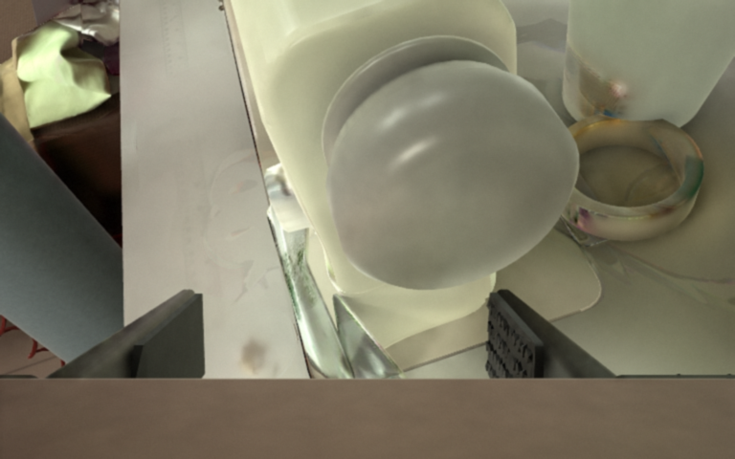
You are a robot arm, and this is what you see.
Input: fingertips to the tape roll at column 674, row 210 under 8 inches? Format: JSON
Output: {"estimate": false}
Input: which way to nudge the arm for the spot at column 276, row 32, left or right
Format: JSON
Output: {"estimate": "left"}
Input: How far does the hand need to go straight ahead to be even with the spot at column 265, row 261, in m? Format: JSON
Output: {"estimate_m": 0.248}
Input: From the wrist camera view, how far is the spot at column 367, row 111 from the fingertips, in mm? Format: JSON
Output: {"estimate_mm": 67}
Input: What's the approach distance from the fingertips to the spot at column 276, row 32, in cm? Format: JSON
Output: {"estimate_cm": 3.6}
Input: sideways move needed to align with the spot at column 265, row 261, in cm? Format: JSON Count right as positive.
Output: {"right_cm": -6.4}
